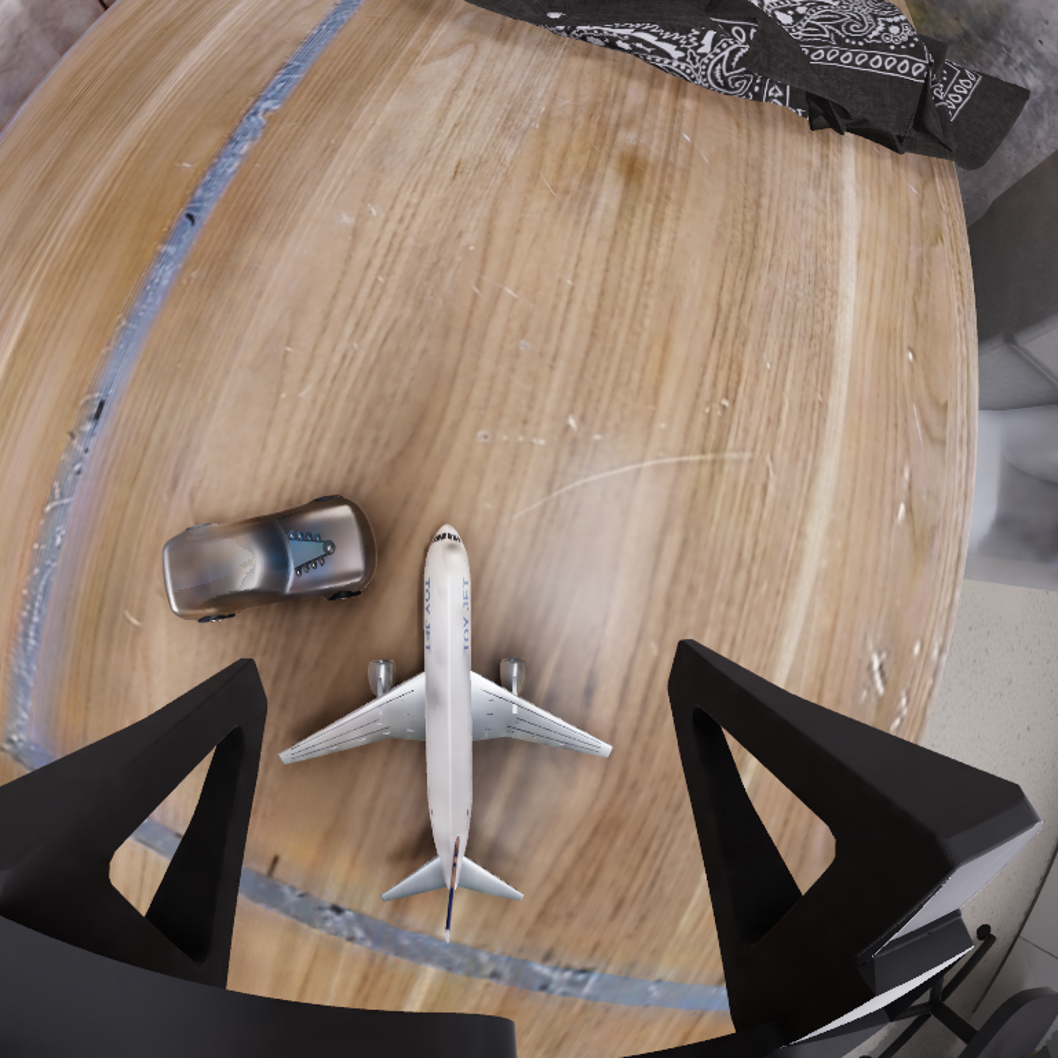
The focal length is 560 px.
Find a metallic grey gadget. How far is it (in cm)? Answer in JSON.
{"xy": [265, 562], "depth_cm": 20.1}
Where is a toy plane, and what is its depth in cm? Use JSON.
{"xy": [449, 711], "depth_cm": 19.5}
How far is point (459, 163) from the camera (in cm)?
24.5
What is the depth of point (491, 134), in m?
0.248
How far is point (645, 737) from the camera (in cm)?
22.0
